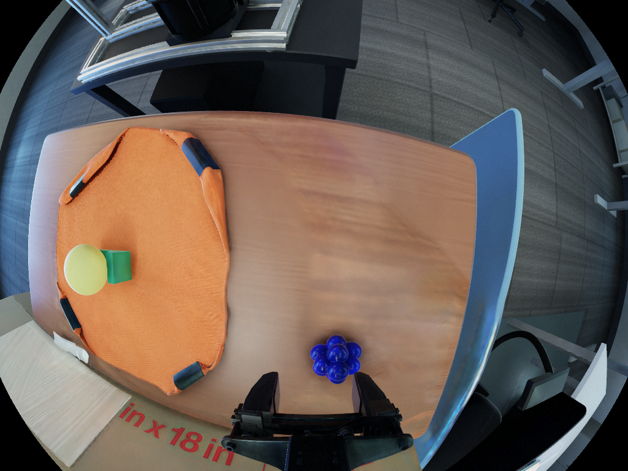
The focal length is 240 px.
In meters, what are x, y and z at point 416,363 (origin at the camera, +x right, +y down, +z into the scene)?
(0.104, 0.130, 0.202)

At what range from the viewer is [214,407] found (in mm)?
201

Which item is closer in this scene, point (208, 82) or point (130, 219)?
point (130, 219)

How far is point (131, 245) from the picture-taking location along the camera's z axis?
7.80 inches

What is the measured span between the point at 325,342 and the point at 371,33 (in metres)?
1.374

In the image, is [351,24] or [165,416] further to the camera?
[351,24]

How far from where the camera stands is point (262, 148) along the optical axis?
0.655 feet

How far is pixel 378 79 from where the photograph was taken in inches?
35.34

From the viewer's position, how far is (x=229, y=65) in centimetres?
47.9

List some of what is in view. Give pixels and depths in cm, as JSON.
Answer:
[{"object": "orange cloth", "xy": [157, 218], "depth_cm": 19.8}]

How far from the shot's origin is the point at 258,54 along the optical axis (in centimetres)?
22.4

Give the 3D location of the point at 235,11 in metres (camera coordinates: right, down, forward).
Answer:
(-0.092, -0.261, 0.177)

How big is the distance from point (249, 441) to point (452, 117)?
4.139 feet

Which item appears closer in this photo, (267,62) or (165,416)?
(165,416)

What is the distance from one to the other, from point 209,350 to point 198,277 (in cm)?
7.5

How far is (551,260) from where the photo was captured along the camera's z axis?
90.8cm

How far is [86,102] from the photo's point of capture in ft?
2.913

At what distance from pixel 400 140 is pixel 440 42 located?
1385 mm
